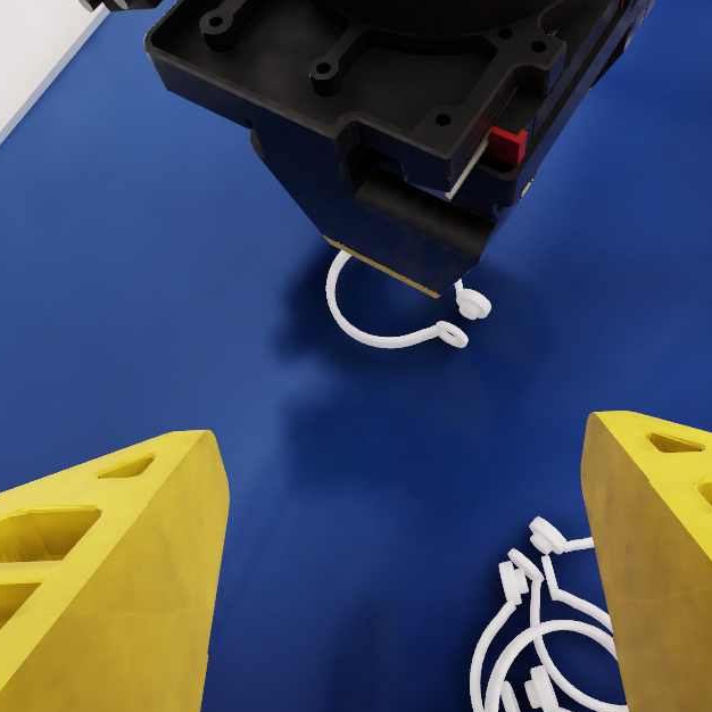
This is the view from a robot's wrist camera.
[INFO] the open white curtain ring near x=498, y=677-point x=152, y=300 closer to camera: the open white curtain ring near x=498, y=677
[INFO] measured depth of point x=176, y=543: 3.3 inches
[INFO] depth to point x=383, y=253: 6.8 inches
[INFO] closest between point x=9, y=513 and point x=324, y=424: point x=9, y=513
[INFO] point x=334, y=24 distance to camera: 4.9 inches
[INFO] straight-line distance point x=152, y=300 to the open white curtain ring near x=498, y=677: 6.5 inches
